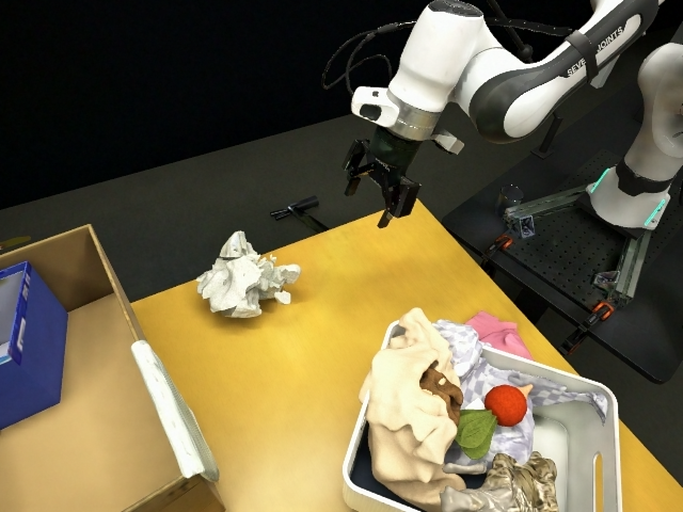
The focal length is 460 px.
Query: Compare the spot at (224,190) with the turnip plushie at pixel (494,410): which one is closer to the camera?
Result: the turnip plushie at pixel (494,410)
Query: How much is the distance from the white towel at pixel (238,290) to the turnip plushie at pixel (494,410)?
Result: 0.50 m
Query: When you look at this photo, can you tell me which of the two, the white towel at pixel (238,290) or the spot at (51,506), is positioned farther away from the camera that took it?
Result: the white towel at pixel (238,290)
Query: Now determine: the spot at (488,209) or the spot at (12,143), which is farther from the camera?
Result: the spot at (12,143)
